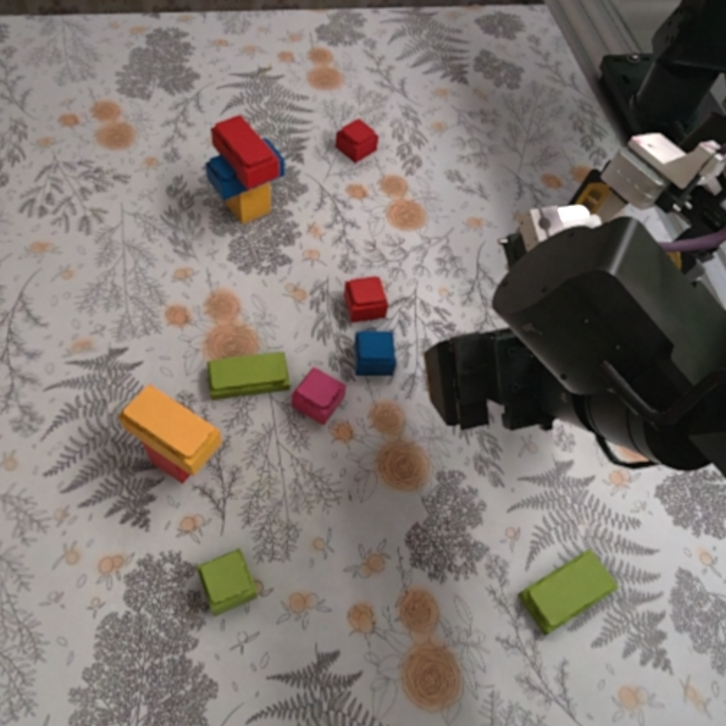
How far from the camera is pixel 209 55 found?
0.752 m

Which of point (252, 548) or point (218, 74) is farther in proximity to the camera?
point (218, 74)

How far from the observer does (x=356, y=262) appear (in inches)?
24.15

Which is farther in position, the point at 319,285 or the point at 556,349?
the point at 319,285

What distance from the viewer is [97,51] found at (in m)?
0.738

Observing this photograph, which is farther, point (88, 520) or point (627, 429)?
point (88, 520)

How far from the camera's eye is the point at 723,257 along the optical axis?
66.6 centimetres

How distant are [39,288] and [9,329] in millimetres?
45

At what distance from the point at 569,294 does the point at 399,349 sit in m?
0.284

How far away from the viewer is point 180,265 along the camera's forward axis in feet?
1.943

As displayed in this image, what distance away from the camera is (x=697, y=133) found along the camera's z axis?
52.2cm

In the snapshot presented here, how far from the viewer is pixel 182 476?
1.562 ft

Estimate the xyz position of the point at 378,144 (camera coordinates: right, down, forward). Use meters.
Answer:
(0.015, -0.228, 0.700)

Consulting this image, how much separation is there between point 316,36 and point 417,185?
26.0 cm

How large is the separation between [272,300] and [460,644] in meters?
0.314

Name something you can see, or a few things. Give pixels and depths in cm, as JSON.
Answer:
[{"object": "long red toy brick", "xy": [231, 140], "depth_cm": 56.4}, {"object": "long green toy brick", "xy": [545, 604], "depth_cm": 45.4}, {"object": "long orange toy brick", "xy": [146, 415], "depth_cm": 44.4}, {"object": "small orange toy brick", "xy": [249, 206], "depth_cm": 61.2}, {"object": "small green toy brick", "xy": [222, 576], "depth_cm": 43.2}]

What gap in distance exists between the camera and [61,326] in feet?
1.795

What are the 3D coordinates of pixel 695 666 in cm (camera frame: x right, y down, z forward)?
(22.5, 20.6, 45.7)
